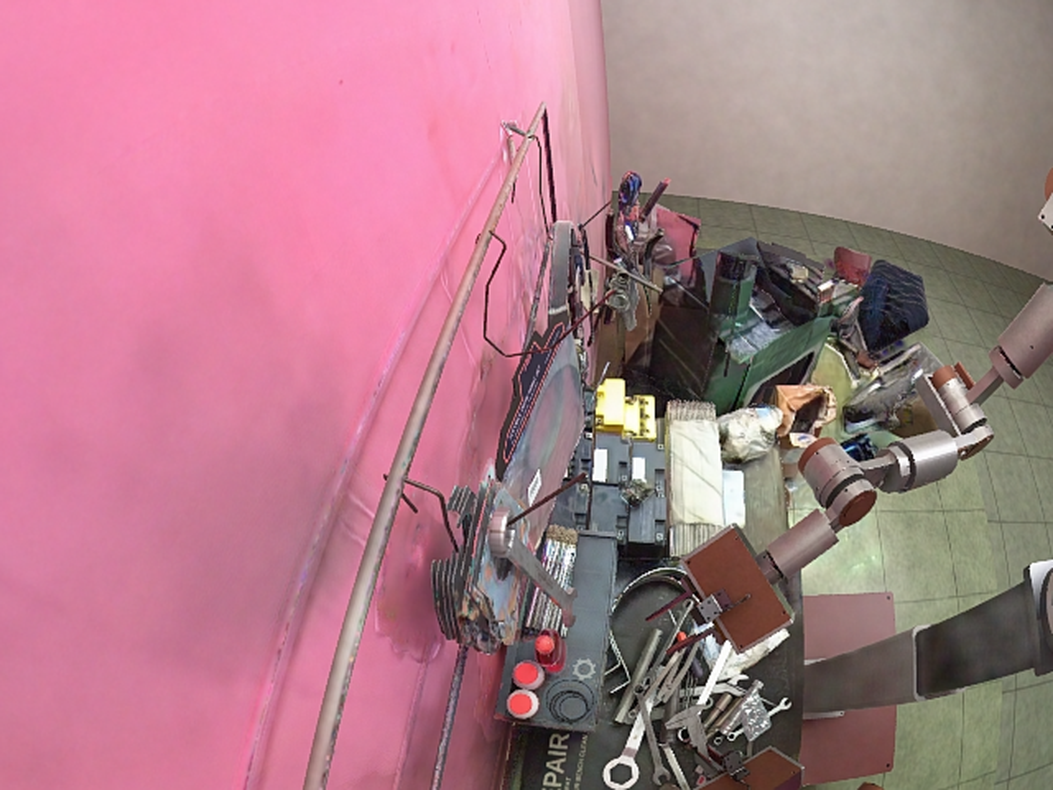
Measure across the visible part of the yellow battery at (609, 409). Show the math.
Physical size ≈ 11.8 cm
Edge pixels: (609, 380), (609, 436)
Size in pixels = 436 - 380 = 56 px
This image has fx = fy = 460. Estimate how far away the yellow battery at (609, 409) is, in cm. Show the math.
Depth = focal length · physical size / size in pixels = 460 · 11.8 / 56 = 96.9 cm
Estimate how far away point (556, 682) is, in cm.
54.0
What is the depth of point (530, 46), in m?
0.57
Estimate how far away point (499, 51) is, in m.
0.43
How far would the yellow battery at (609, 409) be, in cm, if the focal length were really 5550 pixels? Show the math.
Depth = focal length · physical size / size in pixels = 5550 · 11.8 / 56 = 1169.5 cm
